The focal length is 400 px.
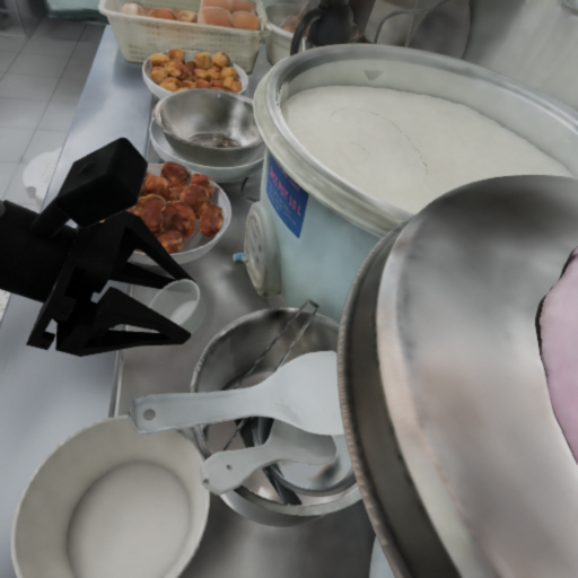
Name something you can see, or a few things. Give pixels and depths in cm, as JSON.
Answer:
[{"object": "white plastic rice scoop", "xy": [227, 469], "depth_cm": 30.2}, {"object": "white plastic utensil", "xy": [312, 390], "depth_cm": 41.0}]

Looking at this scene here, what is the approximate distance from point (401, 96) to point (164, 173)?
387 millimetres

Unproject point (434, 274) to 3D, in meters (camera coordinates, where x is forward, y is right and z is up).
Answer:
(0.226, 0.083, 0.008)

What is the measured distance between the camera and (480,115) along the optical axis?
24.25 inches

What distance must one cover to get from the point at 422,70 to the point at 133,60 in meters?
0.727

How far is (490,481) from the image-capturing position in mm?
157

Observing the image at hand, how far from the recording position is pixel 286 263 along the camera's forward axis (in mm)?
475

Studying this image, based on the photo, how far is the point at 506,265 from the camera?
9.24 inches

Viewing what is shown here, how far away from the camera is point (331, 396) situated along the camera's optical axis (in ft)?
1.350

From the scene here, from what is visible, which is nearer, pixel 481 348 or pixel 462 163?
pixel 481 348

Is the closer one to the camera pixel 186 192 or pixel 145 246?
pixel 145 246

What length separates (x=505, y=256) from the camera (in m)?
0.240

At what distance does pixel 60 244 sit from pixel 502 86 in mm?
625

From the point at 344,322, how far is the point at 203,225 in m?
0.396

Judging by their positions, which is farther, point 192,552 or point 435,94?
point 435,94

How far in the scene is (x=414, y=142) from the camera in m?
0.507

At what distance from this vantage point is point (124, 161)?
0.220 m

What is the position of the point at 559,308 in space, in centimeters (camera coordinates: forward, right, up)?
(20.0, 13.6, -1.0)
